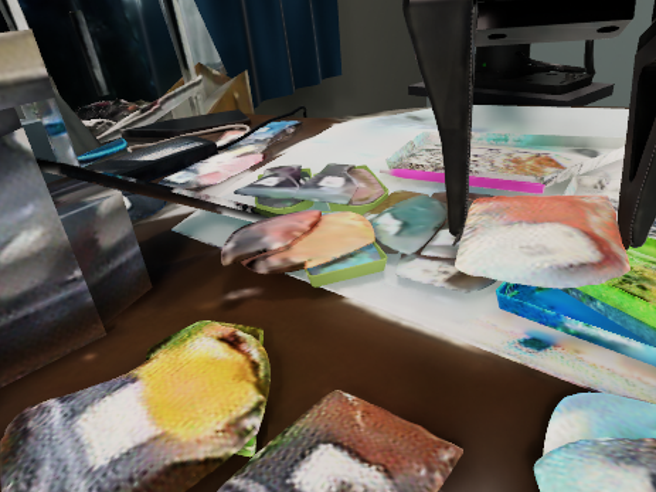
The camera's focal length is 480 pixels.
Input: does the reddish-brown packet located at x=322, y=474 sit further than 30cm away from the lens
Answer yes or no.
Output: no
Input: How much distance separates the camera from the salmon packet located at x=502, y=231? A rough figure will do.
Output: 17cm
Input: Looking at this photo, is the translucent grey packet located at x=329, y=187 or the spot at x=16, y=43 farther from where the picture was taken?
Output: the translucent grey packet located at x=329, y=187
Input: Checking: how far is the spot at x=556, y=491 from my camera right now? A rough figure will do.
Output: 13cm
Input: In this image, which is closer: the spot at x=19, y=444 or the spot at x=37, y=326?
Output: the spot at x=19, y=444
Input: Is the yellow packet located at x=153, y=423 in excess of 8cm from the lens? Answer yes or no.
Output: yes
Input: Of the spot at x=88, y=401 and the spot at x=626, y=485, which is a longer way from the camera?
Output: the spot at x=88, y=401
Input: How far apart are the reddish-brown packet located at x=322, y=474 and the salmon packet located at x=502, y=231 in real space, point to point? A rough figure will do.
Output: 10cm
